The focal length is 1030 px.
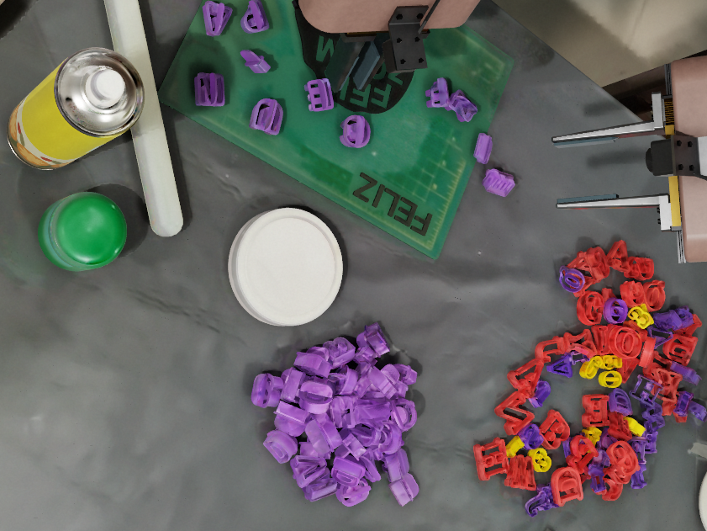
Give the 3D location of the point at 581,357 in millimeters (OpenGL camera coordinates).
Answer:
(232, -93, -1043)

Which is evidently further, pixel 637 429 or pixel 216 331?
pixel 637 429

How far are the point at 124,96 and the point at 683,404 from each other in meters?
0.702

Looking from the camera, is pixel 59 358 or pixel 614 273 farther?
pixel 614 273

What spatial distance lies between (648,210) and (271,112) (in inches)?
17.87

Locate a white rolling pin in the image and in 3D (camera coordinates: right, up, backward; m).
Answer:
(125, 12), at (-0.179, 0.199, -0.805)

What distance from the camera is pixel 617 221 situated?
1.074 metres

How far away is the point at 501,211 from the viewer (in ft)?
3.292

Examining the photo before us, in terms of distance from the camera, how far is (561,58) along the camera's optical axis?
104.8 cm

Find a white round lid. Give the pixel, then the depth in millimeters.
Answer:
(266, 265), 862 millimeters

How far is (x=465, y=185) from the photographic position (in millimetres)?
981

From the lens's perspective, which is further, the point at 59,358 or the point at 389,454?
the point at 389,454

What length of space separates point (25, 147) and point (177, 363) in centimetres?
21.3

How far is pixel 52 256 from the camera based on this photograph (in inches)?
30.60

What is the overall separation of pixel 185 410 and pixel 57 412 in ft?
0.338

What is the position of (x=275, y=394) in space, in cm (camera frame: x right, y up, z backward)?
(-6.5, -10.8, -86.1)

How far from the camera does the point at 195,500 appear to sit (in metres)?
0.843

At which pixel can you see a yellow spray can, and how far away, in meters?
(61, 104), 0.641 meters

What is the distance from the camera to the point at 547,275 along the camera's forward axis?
40.44 inches

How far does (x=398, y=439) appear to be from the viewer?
892 millimetres
